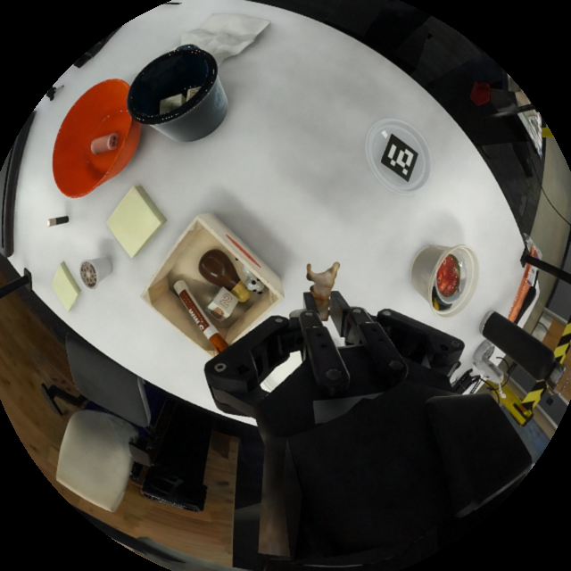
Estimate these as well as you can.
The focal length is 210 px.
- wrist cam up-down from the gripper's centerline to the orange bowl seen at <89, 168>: 18.4 cm up
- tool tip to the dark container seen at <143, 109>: 28.3 cm
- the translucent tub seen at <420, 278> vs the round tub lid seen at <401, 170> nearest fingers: the translucent tub
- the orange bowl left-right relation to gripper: left
